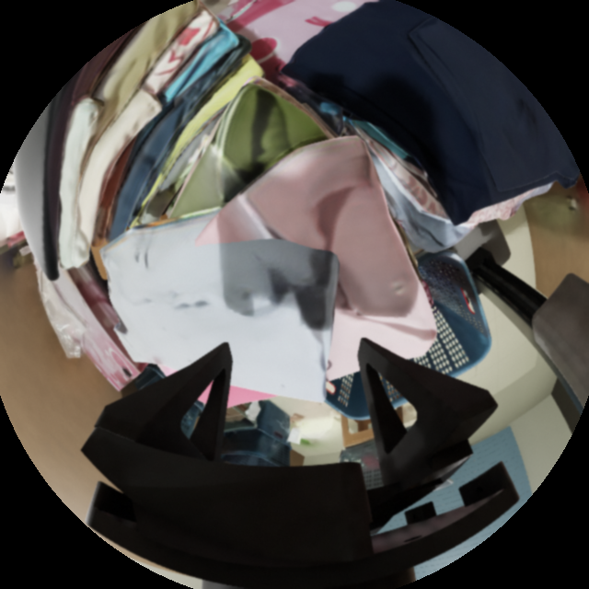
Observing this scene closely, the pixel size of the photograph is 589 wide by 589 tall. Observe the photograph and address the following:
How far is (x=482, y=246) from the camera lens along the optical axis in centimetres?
62.8

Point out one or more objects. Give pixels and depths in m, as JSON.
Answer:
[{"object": "blue laundry basket", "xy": [475, 342], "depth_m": 0.491}, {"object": "folded cream garment", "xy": [94, 172], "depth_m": 0.108}, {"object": "folded pink shirt", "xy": [345, 181], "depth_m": 0.091}]

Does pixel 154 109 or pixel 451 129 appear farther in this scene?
pixel 451 129

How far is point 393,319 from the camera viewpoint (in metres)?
0.136

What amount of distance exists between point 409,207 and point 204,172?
0.975ft

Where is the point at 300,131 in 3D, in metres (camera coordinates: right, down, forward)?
(0.003, -0.094, 0.099)

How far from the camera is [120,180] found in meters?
0.170

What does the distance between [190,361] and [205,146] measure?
0.184 meters

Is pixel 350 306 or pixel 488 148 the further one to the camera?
pixel 488 148

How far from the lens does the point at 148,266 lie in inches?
5.96

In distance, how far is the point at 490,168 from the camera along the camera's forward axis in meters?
0.202

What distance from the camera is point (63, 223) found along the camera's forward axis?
123 millimetres

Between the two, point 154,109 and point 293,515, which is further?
point 154,109

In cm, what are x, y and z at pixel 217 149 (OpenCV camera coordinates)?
(-4.8, -9.0, 10.6)

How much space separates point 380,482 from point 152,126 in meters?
1.211

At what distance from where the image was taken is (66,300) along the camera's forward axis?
28.25 inches

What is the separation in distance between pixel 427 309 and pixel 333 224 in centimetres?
8.9

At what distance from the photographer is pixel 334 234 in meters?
0.108
